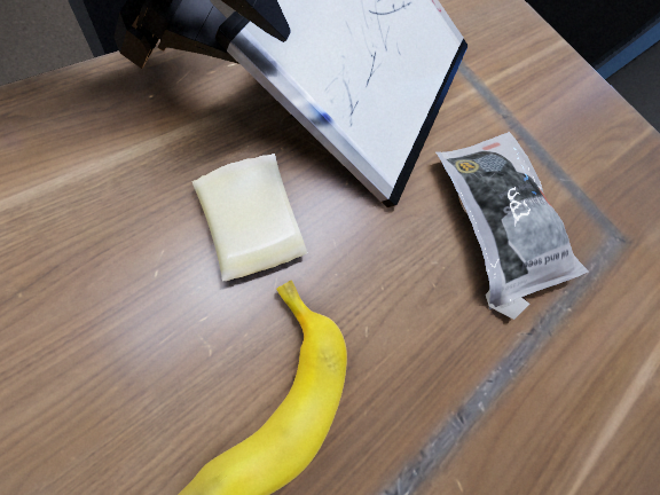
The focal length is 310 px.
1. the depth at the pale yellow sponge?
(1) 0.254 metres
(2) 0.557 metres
(1) 0.254 metres
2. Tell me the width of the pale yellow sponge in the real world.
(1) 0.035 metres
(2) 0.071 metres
(2) 0.071 metres
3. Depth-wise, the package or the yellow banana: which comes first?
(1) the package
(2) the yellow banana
(2) the yellow banana
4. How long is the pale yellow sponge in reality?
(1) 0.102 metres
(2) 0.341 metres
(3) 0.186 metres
(1) 0.102 metres
